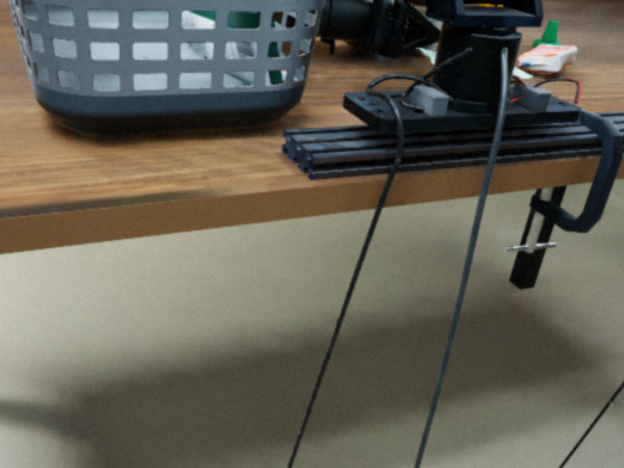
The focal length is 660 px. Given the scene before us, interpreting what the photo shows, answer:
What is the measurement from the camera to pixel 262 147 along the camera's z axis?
1.800ft

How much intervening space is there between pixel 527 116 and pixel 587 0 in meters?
1.201

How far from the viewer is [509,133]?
23.04 inches

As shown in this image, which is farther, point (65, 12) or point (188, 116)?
point (65, 12)

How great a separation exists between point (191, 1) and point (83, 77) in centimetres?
9.5

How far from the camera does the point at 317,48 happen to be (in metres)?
0.888

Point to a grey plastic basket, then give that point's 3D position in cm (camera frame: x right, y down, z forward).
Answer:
(165,78), at (-13.5, -14.3, 60.7)

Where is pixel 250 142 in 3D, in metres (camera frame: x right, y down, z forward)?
(-0.052, -0.077, 0.556)

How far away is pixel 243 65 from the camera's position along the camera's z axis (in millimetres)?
518

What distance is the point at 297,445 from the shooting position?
675mm

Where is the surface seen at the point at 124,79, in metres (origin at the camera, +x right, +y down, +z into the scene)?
(-0.138, -0.114, 0.485)

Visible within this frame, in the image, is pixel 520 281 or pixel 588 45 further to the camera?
pixel 520 281

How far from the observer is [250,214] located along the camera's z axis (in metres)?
0.477

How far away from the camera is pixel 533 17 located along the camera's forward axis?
20.63 inches

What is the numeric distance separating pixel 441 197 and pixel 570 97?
336 mm

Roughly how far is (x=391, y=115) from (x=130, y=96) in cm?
19.6

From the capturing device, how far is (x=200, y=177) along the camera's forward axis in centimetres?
48.3

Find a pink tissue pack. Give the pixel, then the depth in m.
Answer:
(532, 62), 0.857 m

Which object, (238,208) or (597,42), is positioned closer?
(238,208)
